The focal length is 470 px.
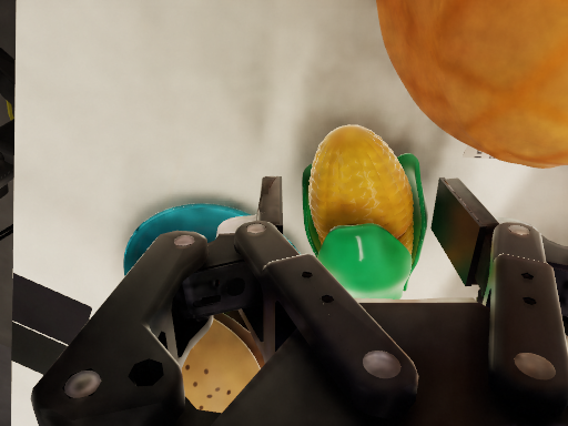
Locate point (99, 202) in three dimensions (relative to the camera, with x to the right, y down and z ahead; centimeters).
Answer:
(-9.1, -0.5, 23.0)

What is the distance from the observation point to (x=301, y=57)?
0.168 metres

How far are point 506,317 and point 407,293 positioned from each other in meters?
0.135

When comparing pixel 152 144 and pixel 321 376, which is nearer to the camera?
pixel 321 376

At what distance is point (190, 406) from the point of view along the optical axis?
83mm

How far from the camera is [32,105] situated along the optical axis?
0.676 ft

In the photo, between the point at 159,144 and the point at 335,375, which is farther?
the point at 159,144

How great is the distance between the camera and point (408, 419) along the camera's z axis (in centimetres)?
7.4

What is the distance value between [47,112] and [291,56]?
11.5cm

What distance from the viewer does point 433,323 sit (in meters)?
0.096

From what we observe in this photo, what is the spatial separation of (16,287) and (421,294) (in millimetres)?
238

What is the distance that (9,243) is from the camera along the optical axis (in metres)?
1.470

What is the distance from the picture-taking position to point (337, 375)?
0.078 meters

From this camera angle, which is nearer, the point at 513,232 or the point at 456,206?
the point at 513,232

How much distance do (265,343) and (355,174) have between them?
0.062 meters

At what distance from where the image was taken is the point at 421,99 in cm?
11.1

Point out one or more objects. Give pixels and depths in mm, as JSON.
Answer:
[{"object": "toy corn cob", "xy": [348, 222], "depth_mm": 156}]

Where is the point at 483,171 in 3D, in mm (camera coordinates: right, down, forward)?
(76, -16, 177)
